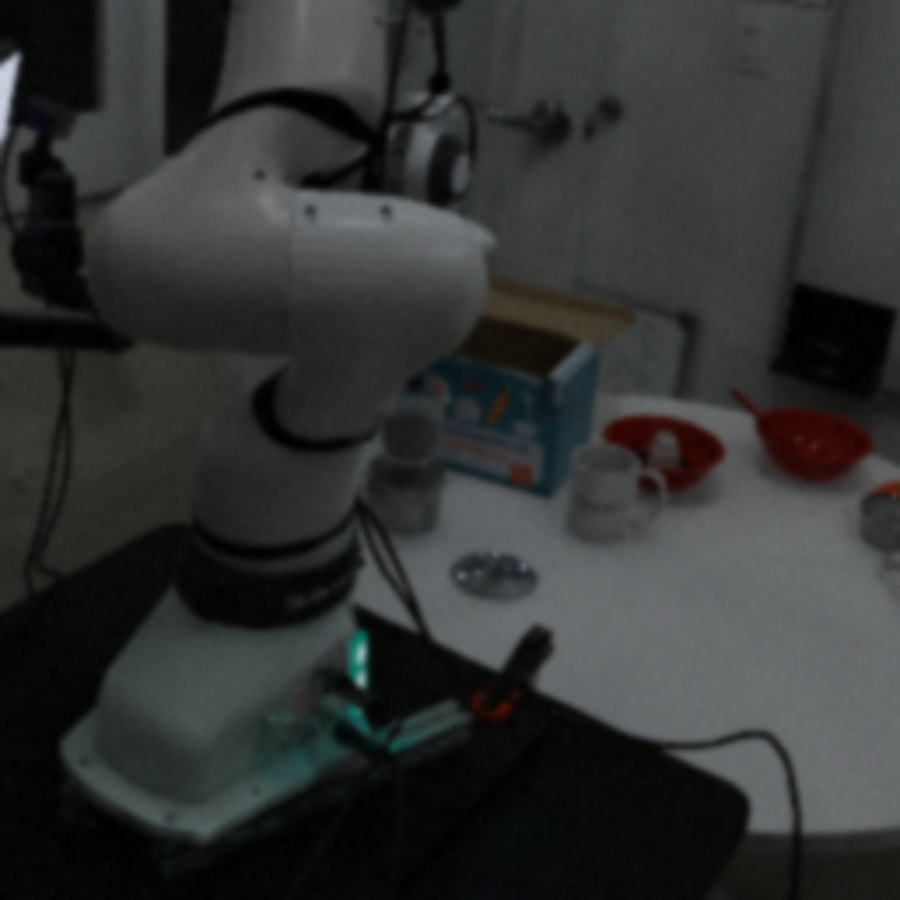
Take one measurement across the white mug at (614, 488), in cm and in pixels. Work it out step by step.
Actual size ≈ 12.0 cm
Edge pixels: (614, 445), (614, 542)
Apparent size = 542 − 445 = 97 px
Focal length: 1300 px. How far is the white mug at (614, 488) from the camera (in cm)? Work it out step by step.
Depth = focal length × actual size ÷ apparent size = 1300 × 12.0 ÷ 97 = 160.8 cm
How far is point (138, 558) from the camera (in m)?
1.193
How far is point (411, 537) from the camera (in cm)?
154.5
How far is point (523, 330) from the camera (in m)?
1.782
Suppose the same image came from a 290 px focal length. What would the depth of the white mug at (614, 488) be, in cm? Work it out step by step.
Depth = focal length × actual size ÷ apparent size = 290 × 12.0 ÷ 97 = 35.9 cm
